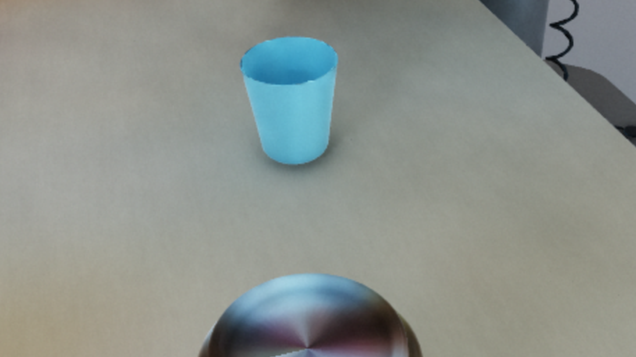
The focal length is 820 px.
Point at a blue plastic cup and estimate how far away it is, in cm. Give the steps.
Pixel: (287, 128)
Opposite edges: (277, 161), (291, 36)
Apparent span = sqrt((291 - 277)^2 + (161 - 36)^2) = 126 px
Actual span ≈ 10.1 cm
Distance from the camera = focal length * actual span / apparent span = 820 * 10.1 / 126 = 65.7 cm
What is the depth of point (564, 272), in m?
0.546
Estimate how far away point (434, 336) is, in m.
0.509
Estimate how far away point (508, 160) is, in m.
0.647
